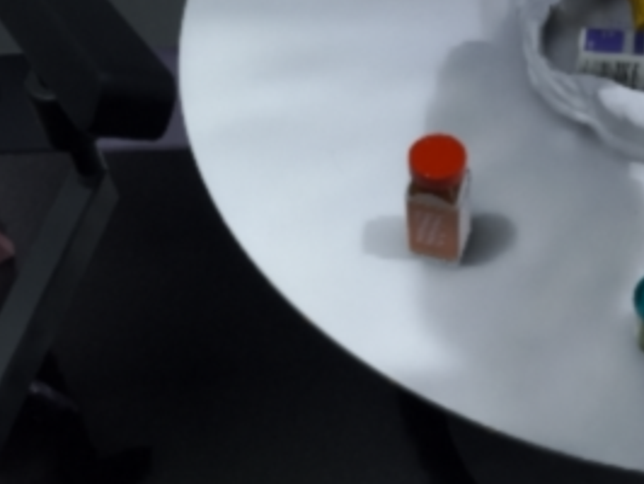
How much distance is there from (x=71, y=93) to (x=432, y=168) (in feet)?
1.498

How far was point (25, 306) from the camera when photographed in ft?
1.715

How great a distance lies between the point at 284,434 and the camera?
1694mm

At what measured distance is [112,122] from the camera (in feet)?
1.442

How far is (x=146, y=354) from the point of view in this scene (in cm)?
180.9

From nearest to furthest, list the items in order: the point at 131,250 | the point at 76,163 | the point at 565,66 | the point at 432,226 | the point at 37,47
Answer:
1. the point at 37,47
2. the point at 76,163
3. the point at 432,226
4. the point at 565,66
5. the point at 131,250

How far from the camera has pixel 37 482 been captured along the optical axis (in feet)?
5.545

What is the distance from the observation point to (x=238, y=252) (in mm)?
1915

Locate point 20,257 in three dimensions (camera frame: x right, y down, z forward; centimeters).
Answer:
(-49.8, 2.7, 195.8)

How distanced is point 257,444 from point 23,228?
23.71 inches

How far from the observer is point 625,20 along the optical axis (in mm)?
1089

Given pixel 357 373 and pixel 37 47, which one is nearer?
pixel 37 47

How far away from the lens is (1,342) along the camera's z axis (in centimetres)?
51.3

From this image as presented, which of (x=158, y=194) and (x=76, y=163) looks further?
(x=158, y=194)

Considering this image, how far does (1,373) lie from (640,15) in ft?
2.423

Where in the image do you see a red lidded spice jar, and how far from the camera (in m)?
(446, 238), 0.915 m

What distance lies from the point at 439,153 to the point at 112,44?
0.455 m

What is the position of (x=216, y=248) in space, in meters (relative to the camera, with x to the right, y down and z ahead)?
(-0.172, 0.011, 1.926)
